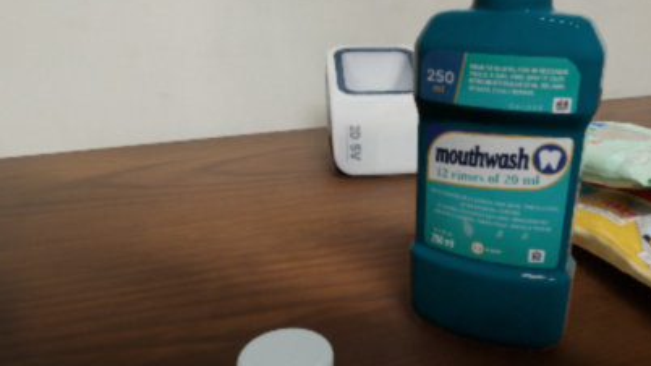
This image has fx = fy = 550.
Input: For this photo, is the teal mouthwash bottle at [491, 185] or the light teal wipes pack at [638, 161] closer to the camera? Tell me briefly.
Output: The teal mouthwash bottle is in front.
Input: How far back from the point at [395, 337] is the point at [112, 264] along the optical axis? Tell me briefly.
Output: 0.083m.
Input: Range to the point at [619, 159]? Tell me briefly.
Output: About 0.281m from the camera.
Input: What's the distance to the point at [512, 214] from the camera position? Tell me briefly.
Output: I'd say 0.207m.
Input: Tell me the distance from the camera to the point at [148, 230]. Tell me briefly.
Output: Maybe 0.368m.
Input: Which one is less deep in the scene, the point at [140, 161] or the point at [462, 224]? Tell me briefly.
Output: The point at [462, 224] is closer.
Input: In the actual world, the light teal wipes pack at [638, 161] is how far from the teal mouthwash bottle at [491, 185]? Tell me briefly.
Output: It comes to 0.120m.
